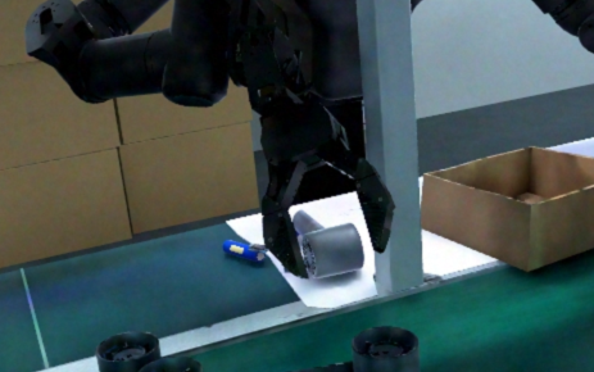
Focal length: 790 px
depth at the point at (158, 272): 107.5 cm
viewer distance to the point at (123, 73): 95.6 cm
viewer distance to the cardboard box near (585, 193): 98.7 cm
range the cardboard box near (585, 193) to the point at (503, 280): 14.8 cm
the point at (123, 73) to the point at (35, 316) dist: 32.1 cm
